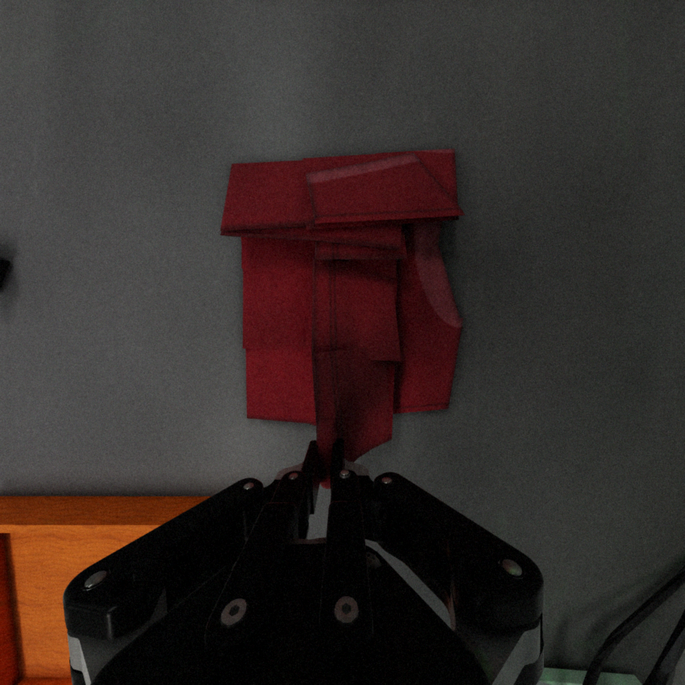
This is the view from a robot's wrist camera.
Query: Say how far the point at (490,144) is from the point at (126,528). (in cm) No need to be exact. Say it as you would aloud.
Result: Fifty-one centimetres.
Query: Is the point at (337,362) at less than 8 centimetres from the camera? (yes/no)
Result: No.
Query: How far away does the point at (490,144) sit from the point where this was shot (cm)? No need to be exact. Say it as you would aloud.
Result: Twenty-four centimetres.
